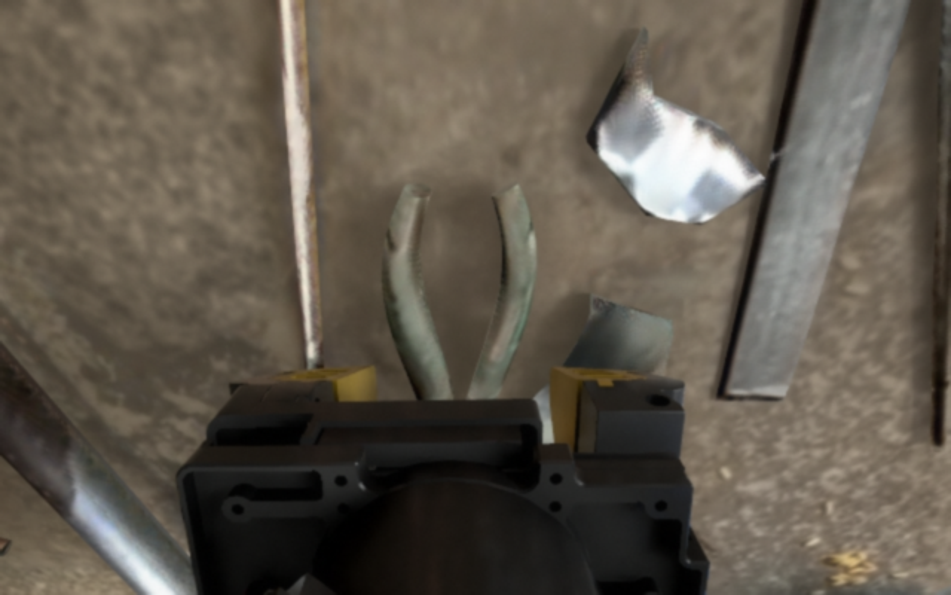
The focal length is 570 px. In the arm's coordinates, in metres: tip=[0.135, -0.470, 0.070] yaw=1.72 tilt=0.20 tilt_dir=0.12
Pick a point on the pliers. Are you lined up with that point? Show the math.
Pliers: pixel (425, 386)
Where the gripper would land: (464, 347)
Gap right in the picture ≈ -0.015 m
Gap up in the picture ≈ -0.005 m
Picture right, in the arm's axes = (cos(yaw), sin(yaw)) = (cos(1.72), sin(1.72)) = (-0.149, 0.989)
Picture up, in the arm's axes = (-sin(yaw), cos(yaw)) = (-0.989, -0.149)
Move = gap right * picture right + gap up * picture up = -0.015 * (-0.149, 0.989) + (-0.005) * (-0.989, -0.149) = (0.007, -0.014) m
Target = tip + move = (0.135, -0.470) + (0.007, -0.014) = (0.142, -0.484) m
Distance to move = sqrt(0.007^2 + (-0.014)^2) = 0.016 m
Lined up (within 0.02 m)? 0.016 < 0.02, so yes
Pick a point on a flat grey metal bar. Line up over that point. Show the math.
Flat grey metal bar: pixel (803, 173)
Where the gripper would land: (464, 347)
Gap right in the picture ≈ 0.114 m
Gap up in the picture ≈ 0.074 m
Picture right, in the arm's axes = (cos(yaw), sin(yaw)) = (cos(1.72), sin(1.72)) = (-0.149, 0.989)
Picture up, in the arm's axes = (-sin(yaw), cos(yaw)) = (-0.989, -0.149)
Move = gap right * picture right + gap up * picture up = 0.114 * (-0.149, 0.989) + 0.074 * (-0.989, -0.149) = (-0.090, 0.102) m
Target = tip + move = (0.135, -0.470) + (-0.090, 0.102) = (0.045, -0.368) m
Distance to move = sqrt((-0.090)^2 + 0.102^2) = 0.136 m
Lined up already (within 0.02 m)? 0.136 >= 0.02, so no
